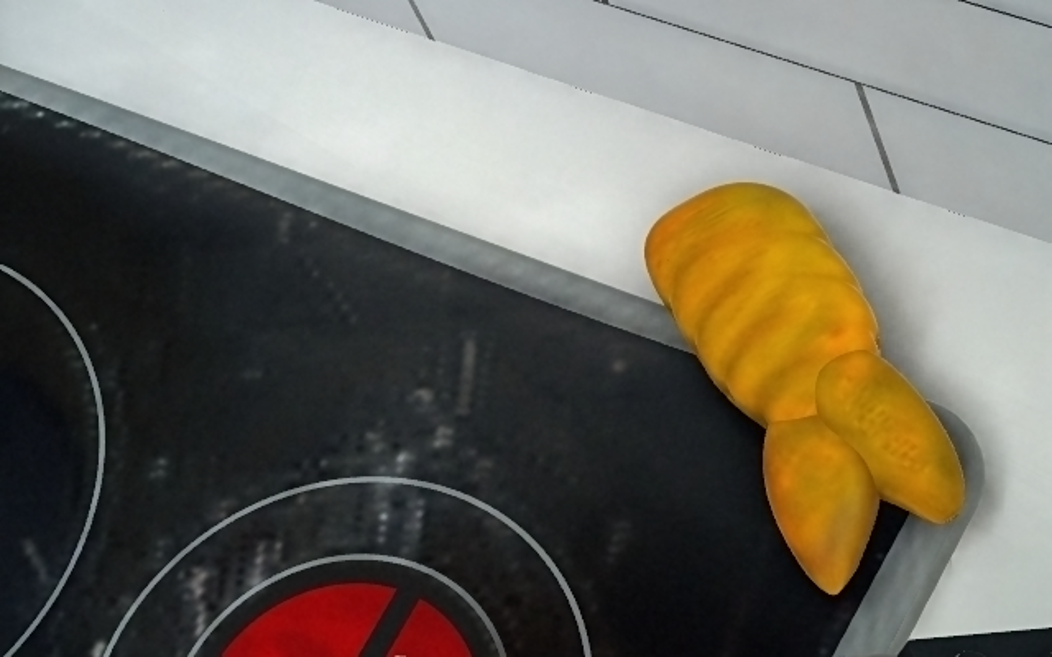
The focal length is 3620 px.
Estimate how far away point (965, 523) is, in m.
0.601
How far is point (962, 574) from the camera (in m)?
0.598
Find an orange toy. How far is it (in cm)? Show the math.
Position in the image: (827, 404)
Opposite edges: (739, 408), (879, 336)
Size in pixels = sqrt((879 - 739)**2 + (408 - 336)**2) = 157 px
Real size ~ 2.7 cm
Depth = focal length * real size / size in pixels = 3620 * 2.7 / 157 = 62.3 cm
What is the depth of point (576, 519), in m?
0.618
